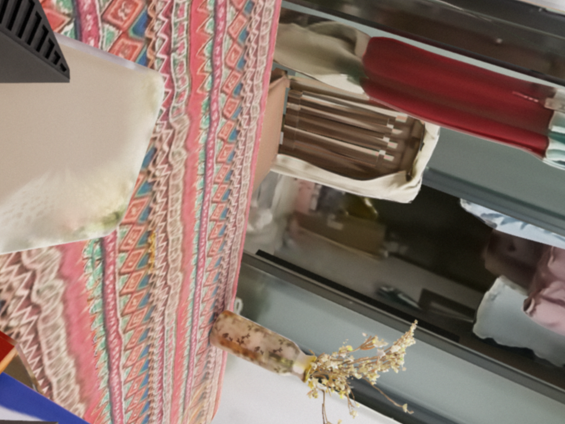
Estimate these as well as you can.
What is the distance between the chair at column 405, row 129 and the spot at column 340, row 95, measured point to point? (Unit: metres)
0.23
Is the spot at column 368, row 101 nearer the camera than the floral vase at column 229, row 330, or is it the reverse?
floral vase at column 229, row 330
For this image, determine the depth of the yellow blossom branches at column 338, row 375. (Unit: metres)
0.96
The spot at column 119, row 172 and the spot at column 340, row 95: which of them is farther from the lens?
spot at column 340, row 95
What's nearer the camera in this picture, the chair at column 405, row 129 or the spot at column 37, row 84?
spot at column 37, row 84
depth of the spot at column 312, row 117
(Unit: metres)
1.81
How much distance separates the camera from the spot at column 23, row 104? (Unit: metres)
0.23
